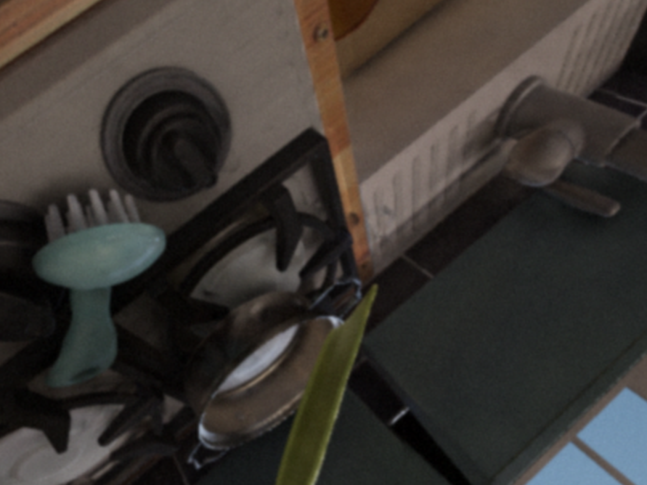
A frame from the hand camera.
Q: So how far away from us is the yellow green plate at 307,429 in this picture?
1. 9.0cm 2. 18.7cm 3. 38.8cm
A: 1. 9.0cm
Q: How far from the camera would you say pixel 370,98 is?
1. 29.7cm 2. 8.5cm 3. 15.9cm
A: 1. 29.7cm
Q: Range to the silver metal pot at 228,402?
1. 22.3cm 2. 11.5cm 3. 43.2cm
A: 1. 22.3cm
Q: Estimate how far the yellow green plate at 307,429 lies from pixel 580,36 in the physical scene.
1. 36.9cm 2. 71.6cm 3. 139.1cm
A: 1. 36.9cm
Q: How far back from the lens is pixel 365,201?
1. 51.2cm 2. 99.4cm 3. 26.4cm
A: 3. 26.4cm
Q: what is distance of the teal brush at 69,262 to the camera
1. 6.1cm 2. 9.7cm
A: 2. 9.7cm
